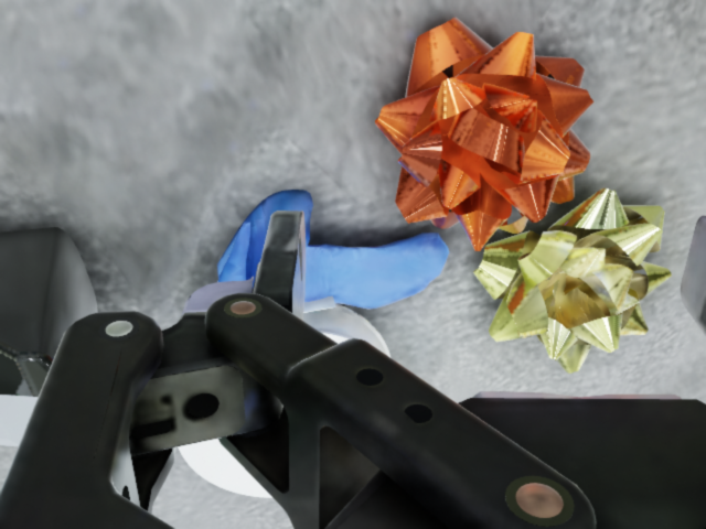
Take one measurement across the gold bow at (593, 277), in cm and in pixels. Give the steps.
Physical span ≈ 6.7 cm
Edges: (488, 329), (660, 245)
Span in the image = √((660 − 488)² + (329 − 245)²) = 191 px
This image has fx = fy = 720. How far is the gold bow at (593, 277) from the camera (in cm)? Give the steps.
Depth = focal length × physical span ÷ span in the image = 720 × 6.7 ÷ 191 = 25.3 cm
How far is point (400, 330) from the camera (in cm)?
27.3
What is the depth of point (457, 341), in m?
0.280
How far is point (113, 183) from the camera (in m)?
0.218
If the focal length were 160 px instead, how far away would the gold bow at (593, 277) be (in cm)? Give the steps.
Depth = focal length × physical span ÷ span in the image = 160 × 6.7 ÷ 191 = 5.6 cm
